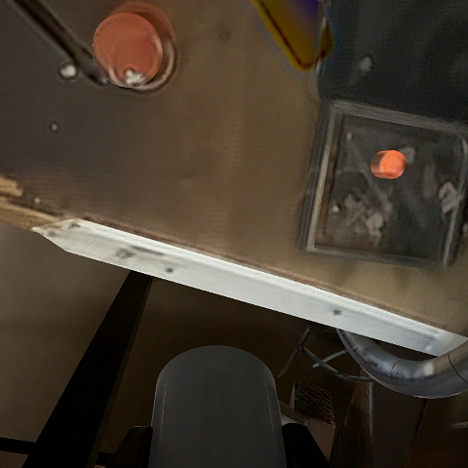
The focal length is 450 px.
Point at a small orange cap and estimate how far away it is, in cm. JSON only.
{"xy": [383, 164], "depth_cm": 20.4}
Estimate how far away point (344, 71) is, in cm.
19.1
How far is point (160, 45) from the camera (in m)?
0.198
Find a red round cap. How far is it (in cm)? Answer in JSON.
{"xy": [125, 37], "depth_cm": 19.7}
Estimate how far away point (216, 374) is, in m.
0.096
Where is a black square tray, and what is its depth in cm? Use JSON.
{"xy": [426, 191], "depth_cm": 21.7}
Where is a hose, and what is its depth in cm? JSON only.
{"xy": [444, 371], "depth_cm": 21.8}
